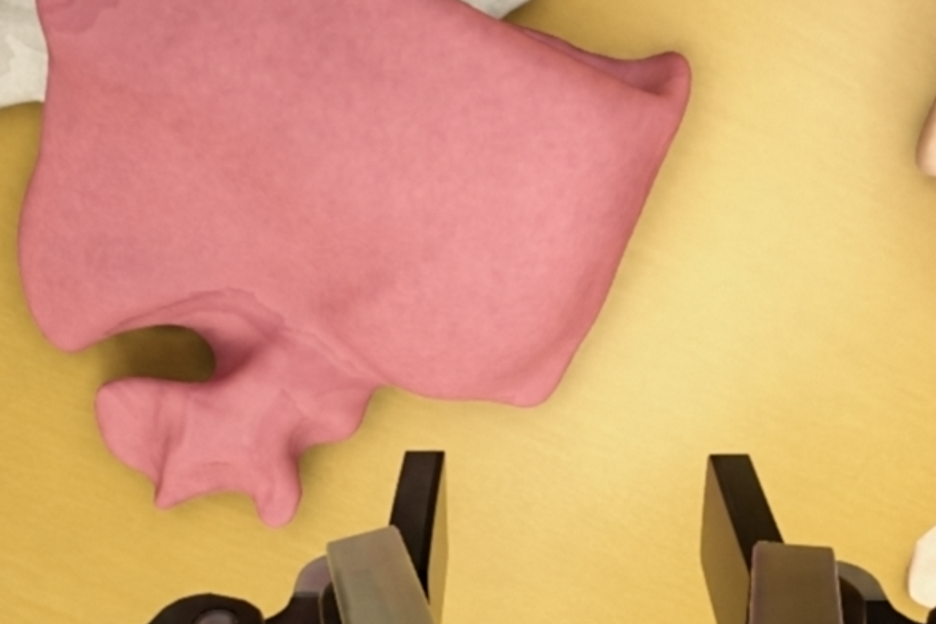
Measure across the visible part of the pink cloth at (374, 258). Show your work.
Actual size ≈ 17.0 cm
Endpoints: (46, 90), (572, 359)
Apparent size = sqrt((572 - 46)^2 + (359 - 90)^2) = 591 px
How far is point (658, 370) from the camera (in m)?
0.38
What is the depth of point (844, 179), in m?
0.35
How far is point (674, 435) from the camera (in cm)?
39.0
